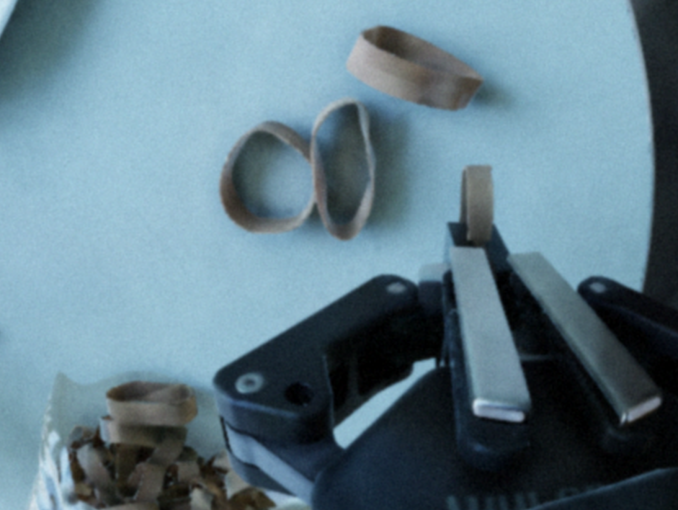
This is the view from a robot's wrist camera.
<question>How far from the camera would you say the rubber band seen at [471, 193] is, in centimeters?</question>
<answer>I'd estimate 14.3 cm.</answer>
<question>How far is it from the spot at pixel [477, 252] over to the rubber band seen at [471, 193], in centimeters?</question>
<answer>Looks like 3.0 cm.</answer>
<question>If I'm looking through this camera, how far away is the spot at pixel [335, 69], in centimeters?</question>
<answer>The spot at pixel [335, 69] sits about 17.4 cm away.</answer>
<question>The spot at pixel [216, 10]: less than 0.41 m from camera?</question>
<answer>yep</answer>
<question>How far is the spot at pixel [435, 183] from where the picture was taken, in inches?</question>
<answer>7.6 in from the camera.</answer>
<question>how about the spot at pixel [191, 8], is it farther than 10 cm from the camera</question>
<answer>yep</answer>
